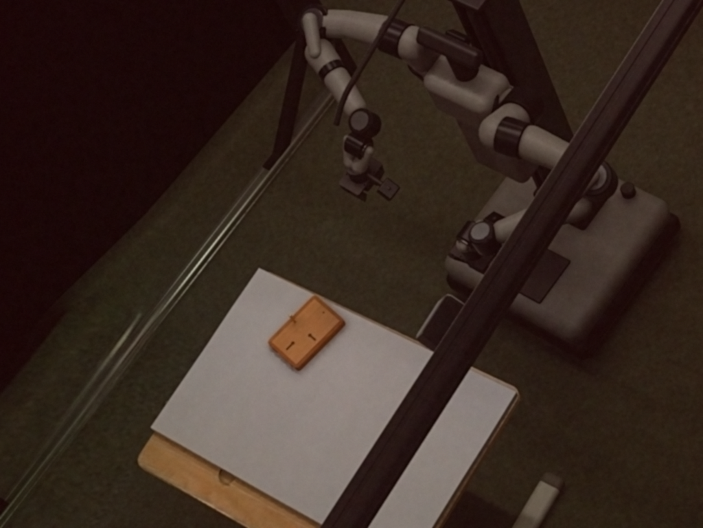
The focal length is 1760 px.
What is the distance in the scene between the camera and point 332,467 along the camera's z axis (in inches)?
166.33

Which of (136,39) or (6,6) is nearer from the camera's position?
(6,6)

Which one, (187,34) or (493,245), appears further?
(187,34)

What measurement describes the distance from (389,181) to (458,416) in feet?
1.95

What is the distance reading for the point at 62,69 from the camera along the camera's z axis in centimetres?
484.1

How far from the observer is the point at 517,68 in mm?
4226

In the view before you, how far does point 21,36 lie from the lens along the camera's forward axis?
465.9cm

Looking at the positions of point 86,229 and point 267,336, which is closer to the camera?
point 267,336

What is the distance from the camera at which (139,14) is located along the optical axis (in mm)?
4951

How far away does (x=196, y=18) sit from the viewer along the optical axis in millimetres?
5139

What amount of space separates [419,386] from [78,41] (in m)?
2.61

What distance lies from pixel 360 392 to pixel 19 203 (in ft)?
4.28

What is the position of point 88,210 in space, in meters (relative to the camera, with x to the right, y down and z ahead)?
(-0.783, -0.159, 5.256)

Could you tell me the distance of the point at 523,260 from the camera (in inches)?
99.87

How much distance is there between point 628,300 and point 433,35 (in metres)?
1.14

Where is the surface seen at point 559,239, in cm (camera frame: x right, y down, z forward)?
(57.0, -6.7, 482.6)

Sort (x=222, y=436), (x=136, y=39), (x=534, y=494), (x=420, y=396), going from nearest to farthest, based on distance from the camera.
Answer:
1. (x=420, y=396)
2. (x=222, y=436)
3. (x=534, y=494)
4. (x=136, y=39)

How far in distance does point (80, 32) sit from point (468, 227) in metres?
1.38

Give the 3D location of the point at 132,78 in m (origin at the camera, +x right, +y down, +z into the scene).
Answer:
(-0.631, -0.532, 5.072)

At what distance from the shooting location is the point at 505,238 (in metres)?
3.98

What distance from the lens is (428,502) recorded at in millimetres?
4101

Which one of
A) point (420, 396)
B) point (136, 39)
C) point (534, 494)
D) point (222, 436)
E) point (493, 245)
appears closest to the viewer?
point (420, 396)

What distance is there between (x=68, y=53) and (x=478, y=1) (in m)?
1.35
